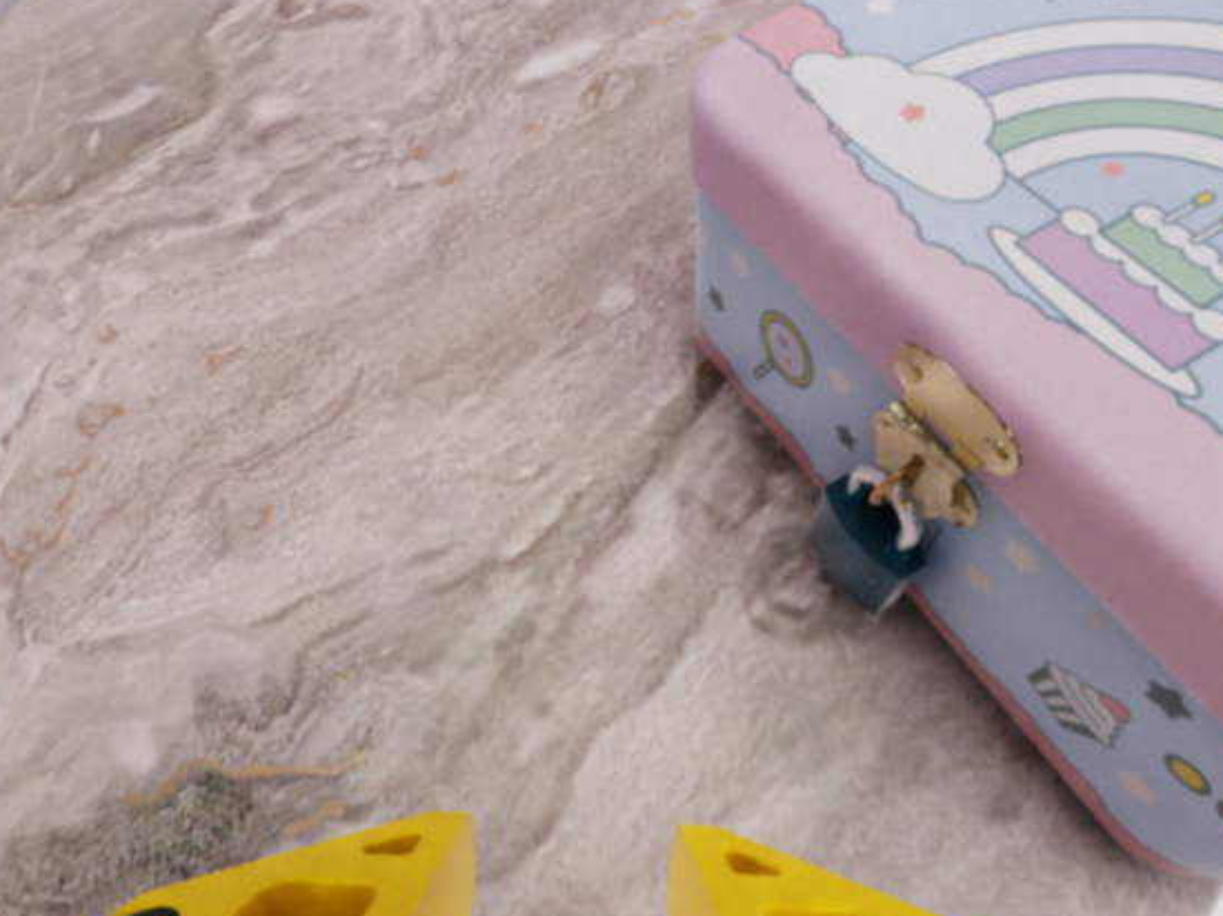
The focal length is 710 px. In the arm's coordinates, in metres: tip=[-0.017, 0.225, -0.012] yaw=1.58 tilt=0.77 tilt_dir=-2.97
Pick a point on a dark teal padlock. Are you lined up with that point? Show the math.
Dark teal padlock: at (866, 532)
Where the gripper would land if lowered vertically: (622, 847)
Error right in the picture ~ 0.051 m
Error up in the picture ~ 0.063 m
Picture right, in the arm's axes = (cos(yaw), sin(yaw)) = (cos(1.58), sin(1.58)) = (-0.009, 1.000)
Picture up, in the arm's axes = (-sin(yaw), cos(yaw)) = (-1.000, -0.009)
Move = error right * picture right + error up * picture up = 0.051 * (-0.009, 1.000) + 0.063 * (-1.000, -0.009) = (-0.063, 0.050) m
New position = tip + move = (-0.017, 0.225) + (-0.063, 0.050) = (-0.080, 0.275) m
Distance to move = sqrt((-0.063)**2 + 0.050**2) = 0.080 m
Lined up (within 0.02 m)? 0.080 >= 0.02, so no
